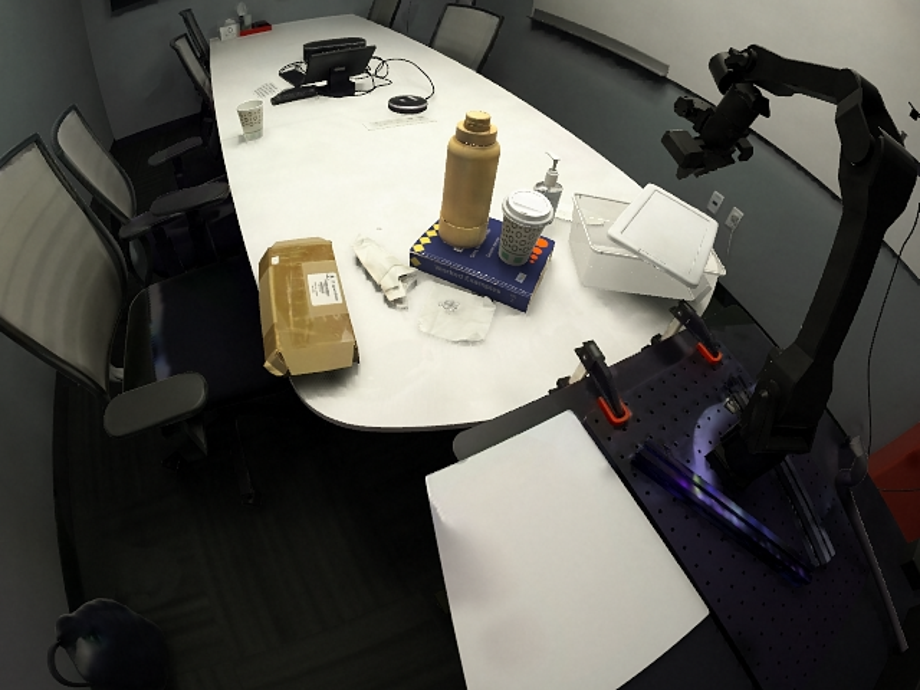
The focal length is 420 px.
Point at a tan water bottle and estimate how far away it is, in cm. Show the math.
Location: (476, 187)
Endpoints: (442, 189), (492, 196)
Size in the image = √((492 − 442)² + (196 − 189)²) = 50 px
Physical size ≈ 8.8 cm
Depth = focal length × physical size / size in the image = 420 × 8.8 / 50 = 73.9 cm
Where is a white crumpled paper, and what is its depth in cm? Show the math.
Location: (470, 318)
Endpoints: (423, 306), (490, 324)
Size in the image = √((490 − 423)² + (324 − 306)²) = 69 px
Physical size ≈ 12.2 cm
Depth = focal length × physical size / size in the image = 420 × 12.2 / 69 = 74.3 cm
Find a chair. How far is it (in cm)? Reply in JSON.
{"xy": [74, 258], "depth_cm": 69.5}
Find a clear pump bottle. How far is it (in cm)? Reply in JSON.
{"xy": [554, 191], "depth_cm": 86.4}
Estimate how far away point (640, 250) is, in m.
0.728
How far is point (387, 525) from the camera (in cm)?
118.8
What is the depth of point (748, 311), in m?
1.863
